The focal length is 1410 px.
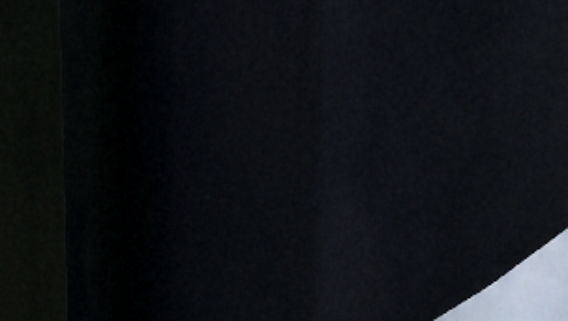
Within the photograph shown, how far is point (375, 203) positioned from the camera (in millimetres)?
636

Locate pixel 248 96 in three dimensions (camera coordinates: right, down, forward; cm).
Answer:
(-1.5, -2.7, 59.8)

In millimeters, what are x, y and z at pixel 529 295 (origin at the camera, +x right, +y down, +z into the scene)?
(191, 105, 1107)

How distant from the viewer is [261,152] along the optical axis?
1.973 feet

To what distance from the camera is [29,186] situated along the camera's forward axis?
625 mm

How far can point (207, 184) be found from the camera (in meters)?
0.623

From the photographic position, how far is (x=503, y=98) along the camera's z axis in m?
0.724

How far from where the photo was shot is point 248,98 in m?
0.599

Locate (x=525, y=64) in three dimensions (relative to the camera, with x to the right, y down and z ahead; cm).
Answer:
(12.7, -5.0, 74.0)

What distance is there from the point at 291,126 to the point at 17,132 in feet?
0.413

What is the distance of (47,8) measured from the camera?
59.5cm

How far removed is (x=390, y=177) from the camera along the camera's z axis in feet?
2.109

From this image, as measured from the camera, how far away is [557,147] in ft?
2.624

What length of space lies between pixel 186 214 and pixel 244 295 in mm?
45

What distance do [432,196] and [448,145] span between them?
26 millimetres
